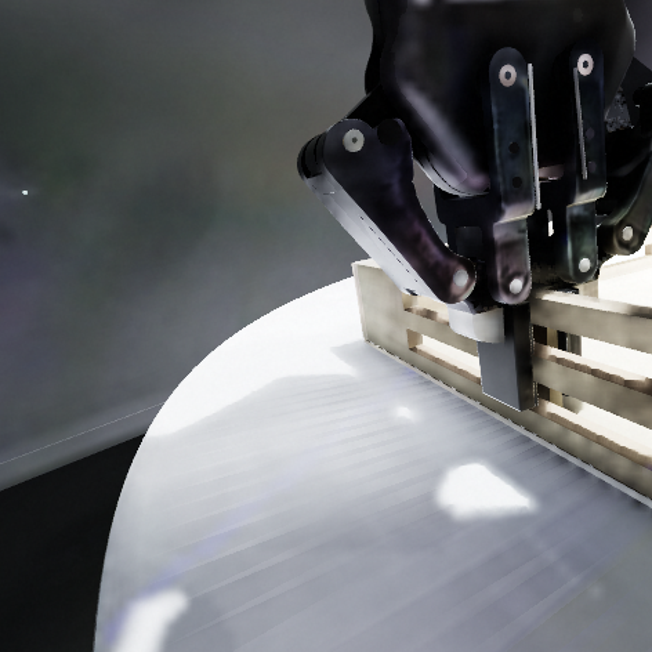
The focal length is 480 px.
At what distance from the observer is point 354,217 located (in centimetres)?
13.4

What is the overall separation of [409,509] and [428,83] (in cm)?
11.8

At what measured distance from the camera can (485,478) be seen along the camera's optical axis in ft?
0.484

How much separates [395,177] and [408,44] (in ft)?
0.108

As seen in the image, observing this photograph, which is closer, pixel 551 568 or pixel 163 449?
pixel 551 568

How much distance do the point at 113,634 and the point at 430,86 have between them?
0.157 metres

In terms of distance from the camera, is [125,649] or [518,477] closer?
[125,649]

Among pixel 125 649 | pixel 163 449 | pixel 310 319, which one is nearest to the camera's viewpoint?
pixel 125 649

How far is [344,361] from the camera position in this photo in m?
0.279

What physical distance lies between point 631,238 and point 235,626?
16.0cm

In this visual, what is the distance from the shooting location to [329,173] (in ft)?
0.397

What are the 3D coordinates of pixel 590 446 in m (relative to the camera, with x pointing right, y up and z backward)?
(0.077, -0.035, -0.137)

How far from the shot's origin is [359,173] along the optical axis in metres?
0.122

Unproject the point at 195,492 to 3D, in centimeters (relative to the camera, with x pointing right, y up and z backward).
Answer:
(-4.6, -5.9, -16.9)

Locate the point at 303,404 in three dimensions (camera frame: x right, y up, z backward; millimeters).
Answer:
(-11, -37, -228)

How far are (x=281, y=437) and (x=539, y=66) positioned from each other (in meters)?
0.156

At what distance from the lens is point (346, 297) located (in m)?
0.460

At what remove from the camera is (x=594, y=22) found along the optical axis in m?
0.137

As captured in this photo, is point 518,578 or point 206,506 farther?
point 206,506

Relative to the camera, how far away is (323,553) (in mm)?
128

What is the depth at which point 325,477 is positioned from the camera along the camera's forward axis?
0.164 m

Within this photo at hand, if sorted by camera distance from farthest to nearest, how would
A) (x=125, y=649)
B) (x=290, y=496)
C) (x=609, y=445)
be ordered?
(x=290, y=496), (x=609, y=445), (x=125, y=649)

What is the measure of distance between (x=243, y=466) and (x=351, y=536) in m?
0.062
